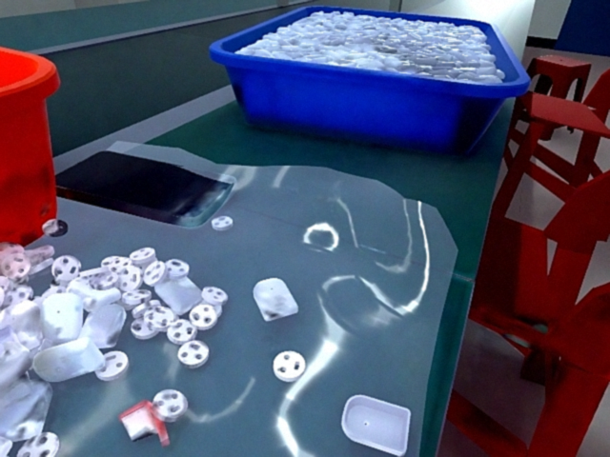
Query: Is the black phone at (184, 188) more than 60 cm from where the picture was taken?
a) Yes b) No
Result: b
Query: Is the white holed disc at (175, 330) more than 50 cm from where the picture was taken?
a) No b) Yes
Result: a
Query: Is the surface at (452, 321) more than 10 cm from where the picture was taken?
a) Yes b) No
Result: a
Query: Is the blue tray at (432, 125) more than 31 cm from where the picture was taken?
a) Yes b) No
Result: a
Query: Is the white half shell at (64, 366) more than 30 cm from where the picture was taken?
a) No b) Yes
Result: a
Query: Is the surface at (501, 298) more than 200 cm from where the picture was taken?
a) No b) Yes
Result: a
